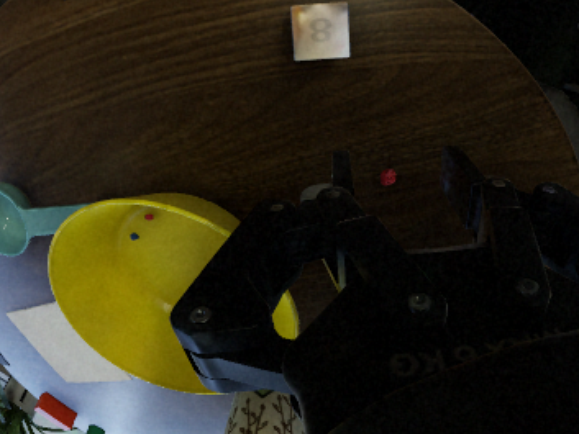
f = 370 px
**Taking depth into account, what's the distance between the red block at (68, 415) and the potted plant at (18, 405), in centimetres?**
About 41.6 cm.

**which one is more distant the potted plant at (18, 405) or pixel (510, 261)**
The potted plant at (18, 405).

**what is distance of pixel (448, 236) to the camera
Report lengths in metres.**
About 0.263 m.

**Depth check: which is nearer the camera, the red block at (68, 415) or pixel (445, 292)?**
Pixel (445, 292).

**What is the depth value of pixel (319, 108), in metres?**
About 0.219 m.

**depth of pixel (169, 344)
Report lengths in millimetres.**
About 292 mm.

